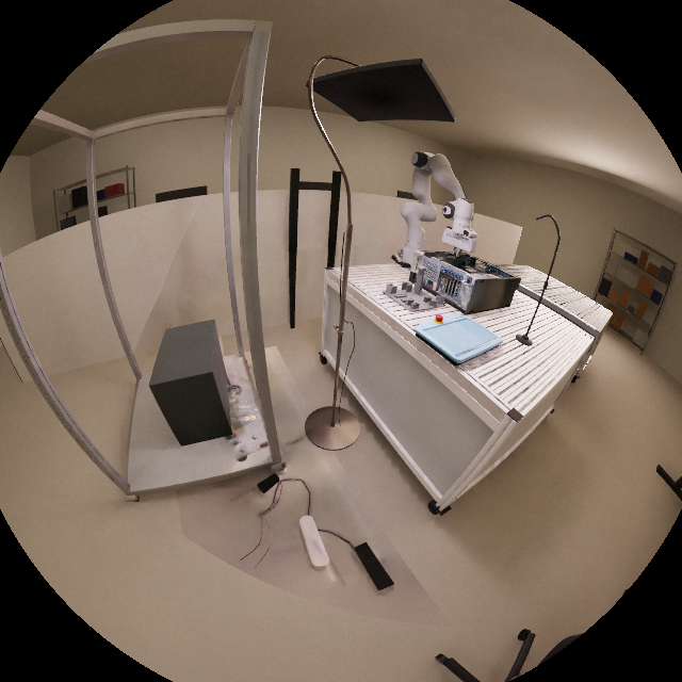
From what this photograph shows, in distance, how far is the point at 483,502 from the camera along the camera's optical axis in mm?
962

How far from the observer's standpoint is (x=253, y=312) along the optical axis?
0.657m

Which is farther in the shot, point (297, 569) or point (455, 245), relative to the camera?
point (455, 245)

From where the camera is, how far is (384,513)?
0.949 m

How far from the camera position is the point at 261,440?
1120mm

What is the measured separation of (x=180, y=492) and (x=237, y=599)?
0.546m

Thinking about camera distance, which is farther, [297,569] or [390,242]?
[390,242]

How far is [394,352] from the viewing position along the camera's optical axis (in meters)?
1.028

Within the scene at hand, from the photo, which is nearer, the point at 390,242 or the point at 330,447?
the point at 330,447

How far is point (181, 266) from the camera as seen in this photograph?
1.562 m

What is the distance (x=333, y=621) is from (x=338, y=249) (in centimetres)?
233.1

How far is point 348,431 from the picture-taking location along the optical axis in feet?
4.309

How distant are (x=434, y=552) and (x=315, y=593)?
49.7cm

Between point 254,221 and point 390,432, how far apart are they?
3.397ft

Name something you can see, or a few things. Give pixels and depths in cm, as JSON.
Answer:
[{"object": "open computer case", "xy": [464, 299], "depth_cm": 106.8}, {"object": "grey parts holder tray", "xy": [407, 292], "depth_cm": 119.3}]

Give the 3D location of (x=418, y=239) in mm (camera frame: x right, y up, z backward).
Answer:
(469, 617, -1461)

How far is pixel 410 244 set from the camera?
149.4 cm

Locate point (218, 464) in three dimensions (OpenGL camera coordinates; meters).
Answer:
(-0.536, -0.541, -0.978)
